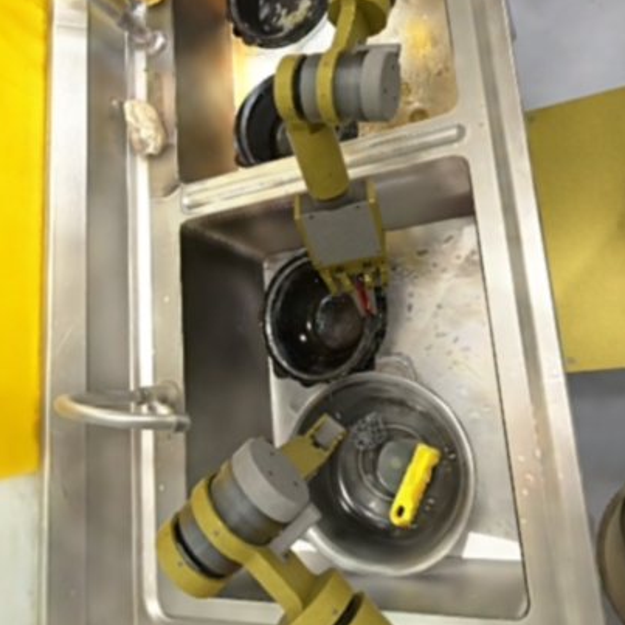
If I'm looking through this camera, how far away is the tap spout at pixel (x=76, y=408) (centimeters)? 59.0
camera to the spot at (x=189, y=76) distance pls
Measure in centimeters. 95.4
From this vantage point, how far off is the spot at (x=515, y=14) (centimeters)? 150.2
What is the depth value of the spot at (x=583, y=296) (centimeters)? 111.6
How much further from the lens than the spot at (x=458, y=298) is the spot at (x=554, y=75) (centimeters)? 49.5
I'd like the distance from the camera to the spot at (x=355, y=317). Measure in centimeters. 95.1
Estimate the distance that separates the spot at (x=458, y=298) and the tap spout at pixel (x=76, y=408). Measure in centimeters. 59.0
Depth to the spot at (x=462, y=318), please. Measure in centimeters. 94.7
